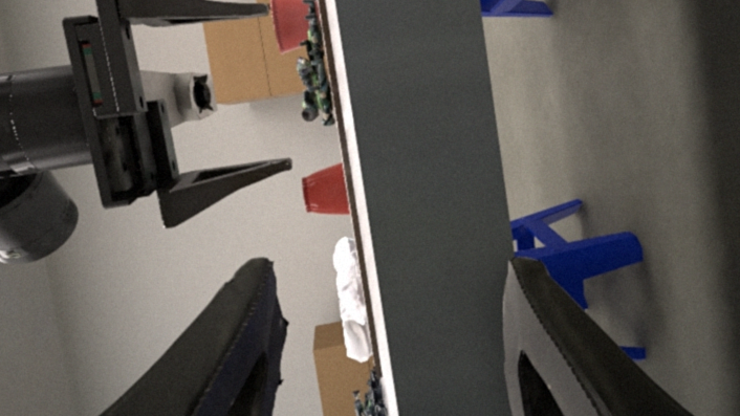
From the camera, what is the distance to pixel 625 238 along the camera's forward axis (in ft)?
4.521

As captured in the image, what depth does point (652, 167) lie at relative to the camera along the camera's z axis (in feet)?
4.063

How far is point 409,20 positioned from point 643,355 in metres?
1.602

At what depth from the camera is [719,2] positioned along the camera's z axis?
91.1 cm

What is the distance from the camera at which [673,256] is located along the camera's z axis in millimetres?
1237

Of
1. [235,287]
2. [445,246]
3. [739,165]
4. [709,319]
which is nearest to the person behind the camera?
[235,287]

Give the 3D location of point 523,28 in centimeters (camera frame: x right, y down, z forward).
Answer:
(56.5, -66.1, 183.9)

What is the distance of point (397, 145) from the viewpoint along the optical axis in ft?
0.356

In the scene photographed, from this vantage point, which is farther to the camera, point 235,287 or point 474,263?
point 474,263

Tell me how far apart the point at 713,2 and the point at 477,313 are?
1100 millimetres

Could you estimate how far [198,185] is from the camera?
291 millimetres

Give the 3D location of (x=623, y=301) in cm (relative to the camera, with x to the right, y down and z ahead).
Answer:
(72.7, 25.8, 153.0)

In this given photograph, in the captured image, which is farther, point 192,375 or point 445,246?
point 445,246

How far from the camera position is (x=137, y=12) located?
258mm

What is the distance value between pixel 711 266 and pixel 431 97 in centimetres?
123.7

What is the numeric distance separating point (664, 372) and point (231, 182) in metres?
1.443

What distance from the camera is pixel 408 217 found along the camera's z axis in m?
0.111

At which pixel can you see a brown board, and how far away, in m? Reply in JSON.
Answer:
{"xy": [339, 105], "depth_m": 0.189}
